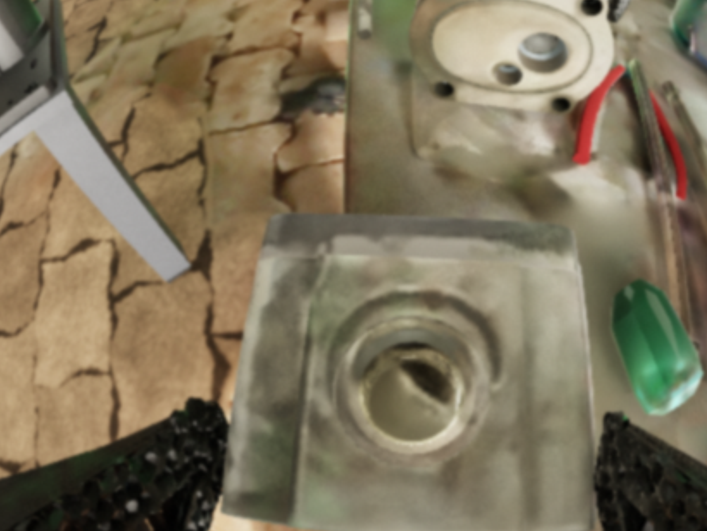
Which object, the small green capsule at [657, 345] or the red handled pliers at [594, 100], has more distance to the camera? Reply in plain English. Looks like the red handled pliers.
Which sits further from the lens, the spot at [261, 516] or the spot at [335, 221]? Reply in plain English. The spot at [335, 221] is the farther one.
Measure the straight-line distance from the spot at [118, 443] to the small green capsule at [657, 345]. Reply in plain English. It's about 0.166 meters.
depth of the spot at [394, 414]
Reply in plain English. 0.100 meters or so.
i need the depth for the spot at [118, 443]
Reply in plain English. Close to 0.070 meters.
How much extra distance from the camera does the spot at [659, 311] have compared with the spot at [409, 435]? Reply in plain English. 0.045 meters behind.
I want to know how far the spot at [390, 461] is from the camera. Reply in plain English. 0.079 meters from the camera.
